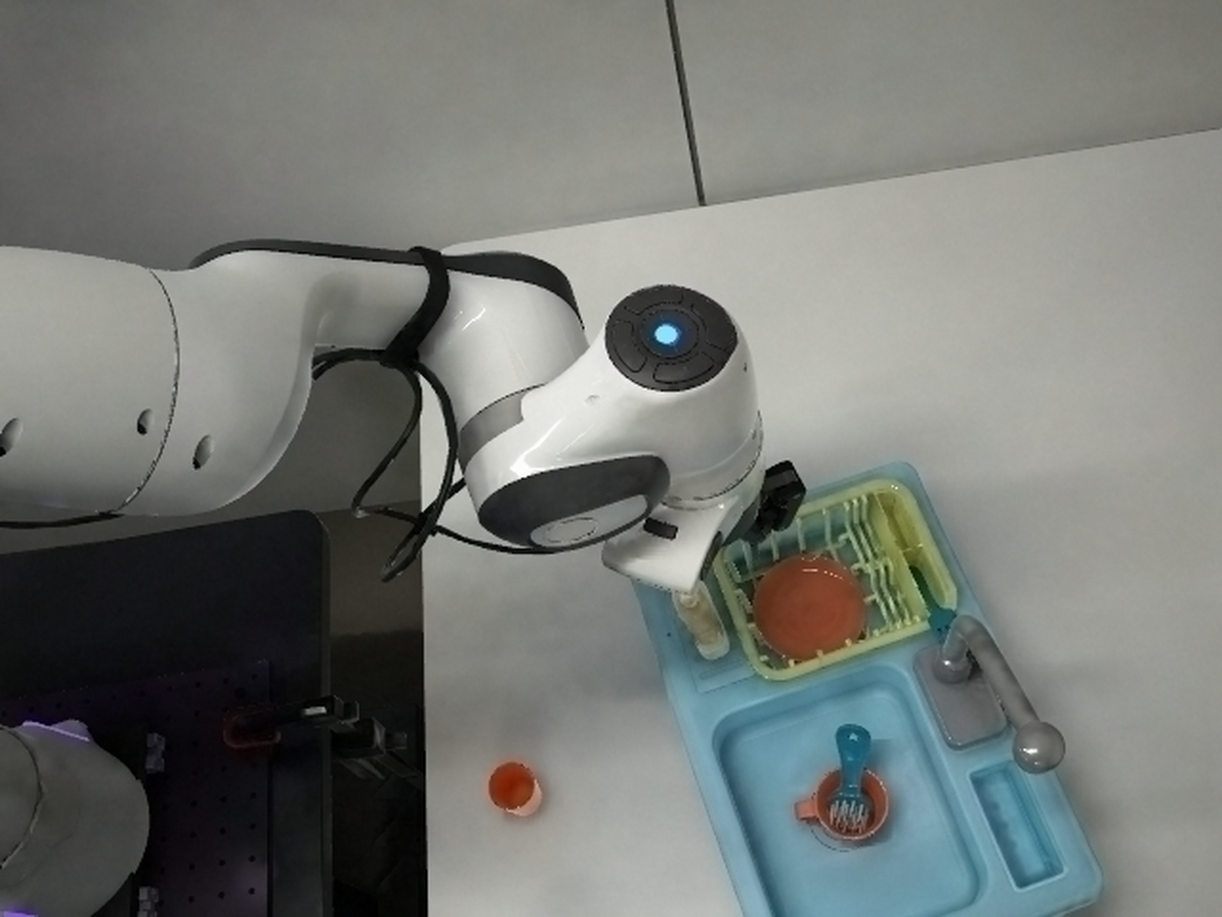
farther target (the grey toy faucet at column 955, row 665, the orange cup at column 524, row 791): orange cup
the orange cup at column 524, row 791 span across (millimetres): 48
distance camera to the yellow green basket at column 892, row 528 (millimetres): 1196
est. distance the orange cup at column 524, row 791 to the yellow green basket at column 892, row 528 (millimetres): 403
